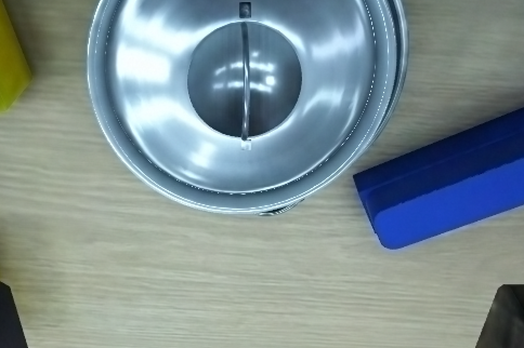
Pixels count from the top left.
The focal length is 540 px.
1. With respect to the TCP, which is closer, the pot lid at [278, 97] or the point at [113, 196]?
The pot lid.
2. lateral delta fingertips to the point at [384, 93]
(Unit: inches) No need to be exact. Spell it out.
Right by two inches.
3. Would moving the gripper 13 inches in its pointing direction leave it still before the point at [348, 27]?
No.
